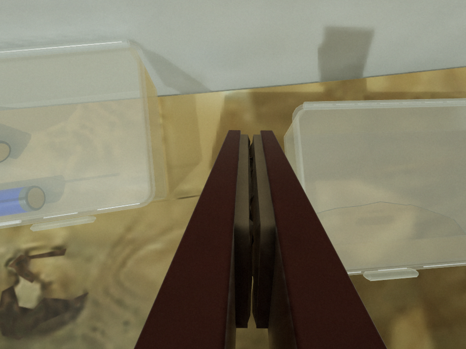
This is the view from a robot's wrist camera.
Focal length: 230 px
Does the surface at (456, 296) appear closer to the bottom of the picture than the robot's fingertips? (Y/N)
Y
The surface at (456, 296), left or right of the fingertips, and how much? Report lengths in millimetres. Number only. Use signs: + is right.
126
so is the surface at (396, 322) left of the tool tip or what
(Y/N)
N
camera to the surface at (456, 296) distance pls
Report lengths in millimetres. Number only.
142
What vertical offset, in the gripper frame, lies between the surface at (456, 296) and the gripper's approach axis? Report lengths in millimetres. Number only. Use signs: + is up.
-103
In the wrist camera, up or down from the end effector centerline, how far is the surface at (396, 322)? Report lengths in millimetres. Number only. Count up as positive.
-111
